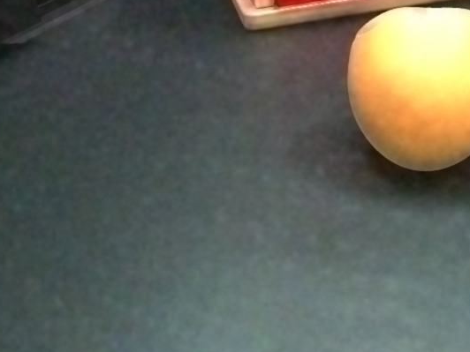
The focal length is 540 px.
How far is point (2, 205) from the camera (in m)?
0.16
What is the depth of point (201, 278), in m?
0.12
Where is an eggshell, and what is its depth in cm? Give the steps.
Position in the image: (423, 69)
Edges: (427, 171), (430, 8)
Span in the image = √((430 − 427)² + (171 − 8)²) = 163 px
True span ≈ 4.1 cm
Depth = focal length × true span ÷ span in the image = 540 × 4.1 ÷ 163 = 13.6 cm
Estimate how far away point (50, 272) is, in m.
0.13
